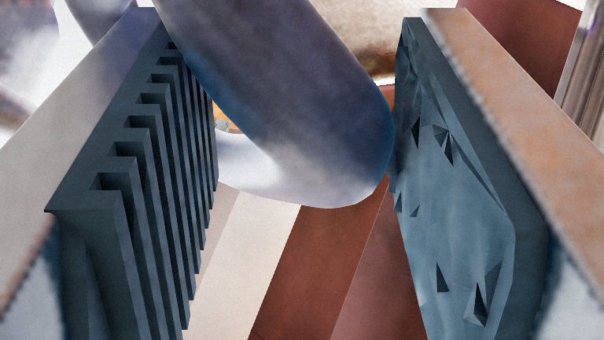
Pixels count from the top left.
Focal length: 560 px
pixel (200, 141) vs pixel (409, 284) closest - pixel (200, 141)
viewer distance to pixel (310, 180) - 63 mm
distance camera to pixel (193, 187) - 61 mm
3D distance between pixel (409, 284) and pixel (464, 76) - 1718 mm
pixel (12, 298) z distance from camera - 28 mm
pixel (464, 76) observed depth - 50 mm
estimated depth of pixel (196, 83) - 63 mm
pixel (310, 180) ↔ pixel (196, 83) distance - 17 mm
